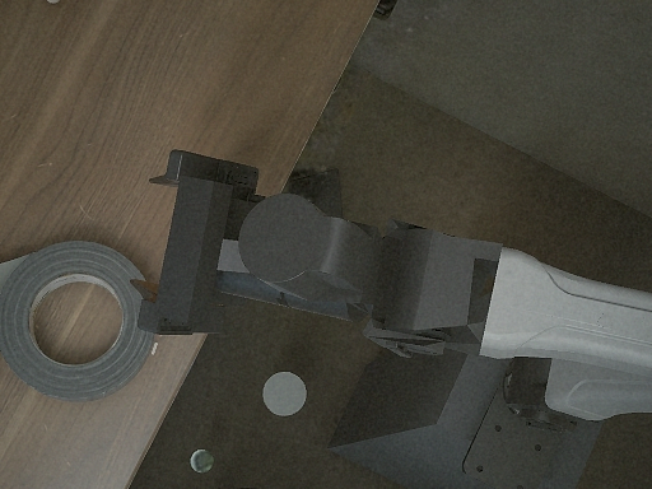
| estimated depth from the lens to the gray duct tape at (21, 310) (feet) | 4.0 |
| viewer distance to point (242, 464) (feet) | 6.9 |
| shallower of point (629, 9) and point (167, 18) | point (167, 18) |
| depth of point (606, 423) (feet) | 7.2 |
